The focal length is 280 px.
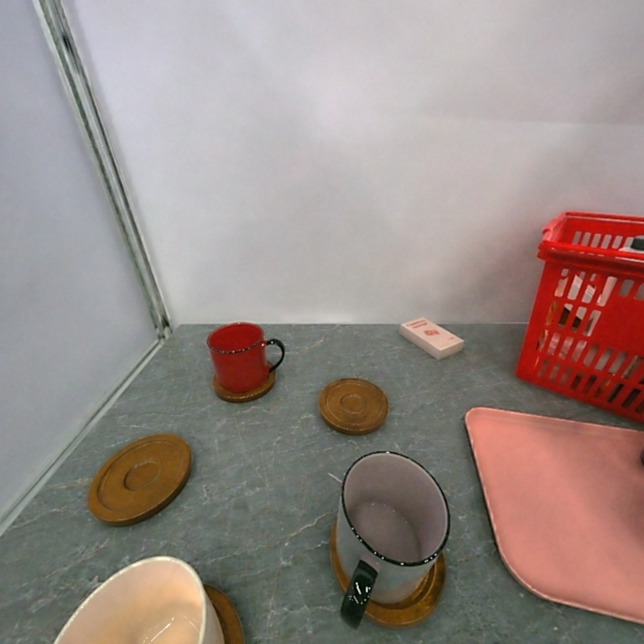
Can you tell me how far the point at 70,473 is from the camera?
35.8cm

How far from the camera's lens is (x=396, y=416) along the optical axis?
0.434 metres

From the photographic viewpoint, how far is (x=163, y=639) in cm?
22.4

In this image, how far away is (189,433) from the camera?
408 mm

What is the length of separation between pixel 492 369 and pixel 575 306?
0.174 m

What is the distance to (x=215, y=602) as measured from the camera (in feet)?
0.799

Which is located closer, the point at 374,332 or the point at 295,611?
the point at 295,611

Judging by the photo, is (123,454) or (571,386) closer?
(123,454)

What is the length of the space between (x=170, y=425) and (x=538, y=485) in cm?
49.2

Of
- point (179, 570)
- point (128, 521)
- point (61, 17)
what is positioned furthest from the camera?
point (61, 17)

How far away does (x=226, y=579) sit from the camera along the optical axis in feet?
0.876

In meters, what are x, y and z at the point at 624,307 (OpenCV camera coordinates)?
(0.390, -0.019, 0.365)

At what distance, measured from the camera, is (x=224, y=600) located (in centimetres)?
24.5

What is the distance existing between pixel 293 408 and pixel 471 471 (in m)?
0.256

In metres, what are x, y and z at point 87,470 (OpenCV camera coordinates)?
(-0.299, 0.189, 0.362)

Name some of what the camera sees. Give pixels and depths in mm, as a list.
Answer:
- red cup (235, 344): 507 mm
- grey cup (405, 520): 294 mm
- red basket (626, 318): 369 mm
- brown coaster (347, 402): 452 mm

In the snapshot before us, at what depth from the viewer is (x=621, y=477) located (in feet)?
1.131

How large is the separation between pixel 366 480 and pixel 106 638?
0.224 m
